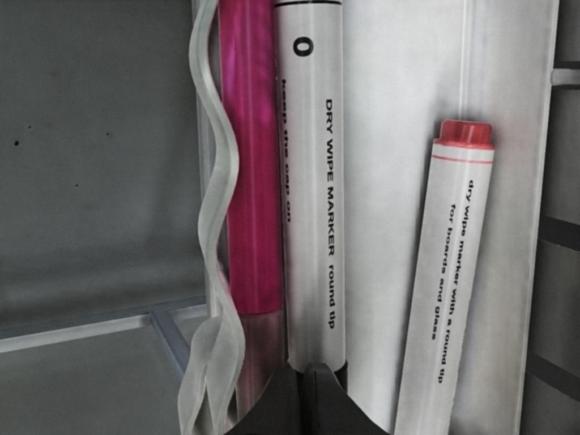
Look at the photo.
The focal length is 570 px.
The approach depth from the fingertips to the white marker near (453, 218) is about 1.9 centimetres.
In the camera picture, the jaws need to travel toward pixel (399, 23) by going up.
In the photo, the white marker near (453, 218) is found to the right of the gripper.
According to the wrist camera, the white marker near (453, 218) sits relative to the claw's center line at 4.6 centimetres up.
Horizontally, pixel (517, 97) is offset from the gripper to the right.
